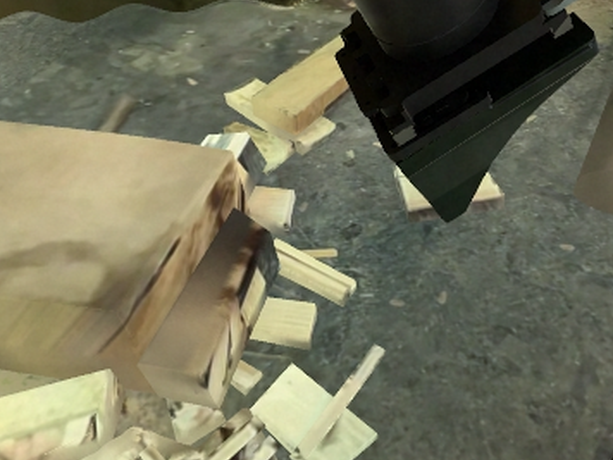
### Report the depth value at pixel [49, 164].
around 0.351 m

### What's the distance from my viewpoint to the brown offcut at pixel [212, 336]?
around 0.305 m

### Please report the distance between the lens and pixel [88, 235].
around 0.315 m

